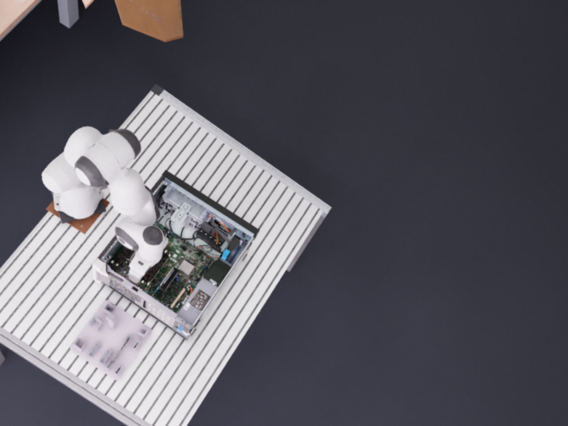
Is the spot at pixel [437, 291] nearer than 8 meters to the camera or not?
Yes.
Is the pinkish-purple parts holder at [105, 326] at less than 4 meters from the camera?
Yes.
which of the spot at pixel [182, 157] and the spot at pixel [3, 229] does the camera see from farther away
The spot at pixel [3, 229].
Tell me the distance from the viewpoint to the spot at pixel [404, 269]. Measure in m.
4.03 meters.
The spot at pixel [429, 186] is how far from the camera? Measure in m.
4.26 meters.
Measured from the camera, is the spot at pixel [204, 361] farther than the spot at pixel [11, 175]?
No.
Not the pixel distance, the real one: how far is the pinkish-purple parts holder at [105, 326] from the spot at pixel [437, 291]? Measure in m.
1.89 meters.
